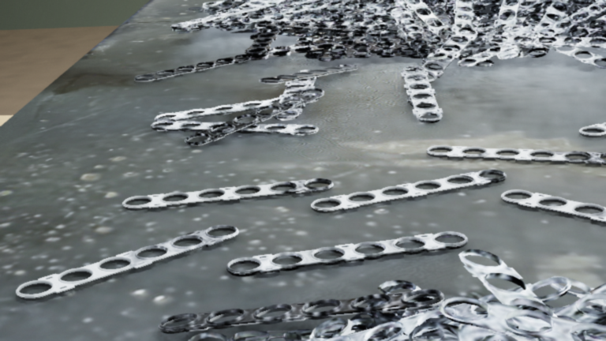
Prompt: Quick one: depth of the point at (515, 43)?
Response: 87.8 cm

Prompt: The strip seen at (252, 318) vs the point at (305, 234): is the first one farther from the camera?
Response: no

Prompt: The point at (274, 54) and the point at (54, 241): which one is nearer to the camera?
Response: the point at (54, 241)

